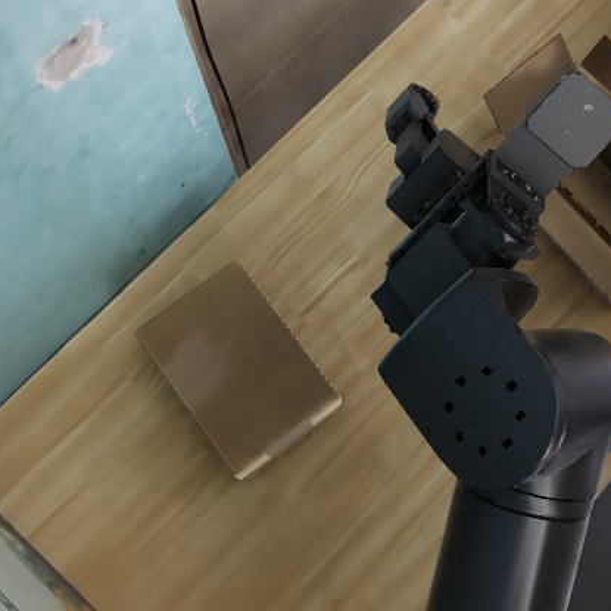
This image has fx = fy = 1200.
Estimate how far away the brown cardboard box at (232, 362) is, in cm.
102.4
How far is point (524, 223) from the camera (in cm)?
66.1
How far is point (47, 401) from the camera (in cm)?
107.6
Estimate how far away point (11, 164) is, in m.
0.783
